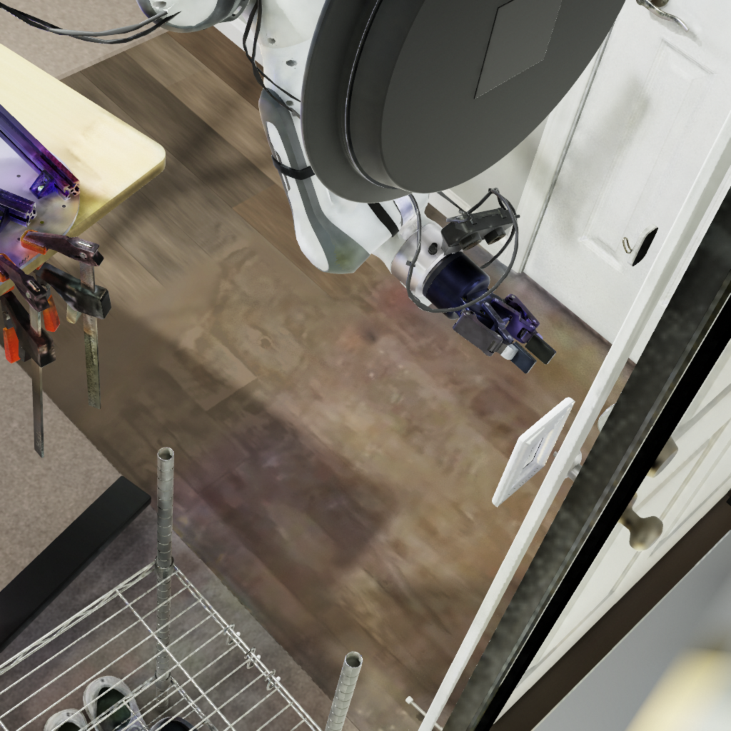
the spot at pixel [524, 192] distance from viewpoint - 2.94 m
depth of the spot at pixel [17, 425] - 2.63 m
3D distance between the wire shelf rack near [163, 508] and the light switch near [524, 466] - 0.63 m
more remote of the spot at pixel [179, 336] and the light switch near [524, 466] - the spot at pixel [179, 336]
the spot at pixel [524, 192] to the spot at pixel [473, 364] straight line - 0.44 m
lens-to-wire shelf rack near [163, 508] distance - 1.70 m
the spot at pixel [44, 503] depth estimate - 2.52 m
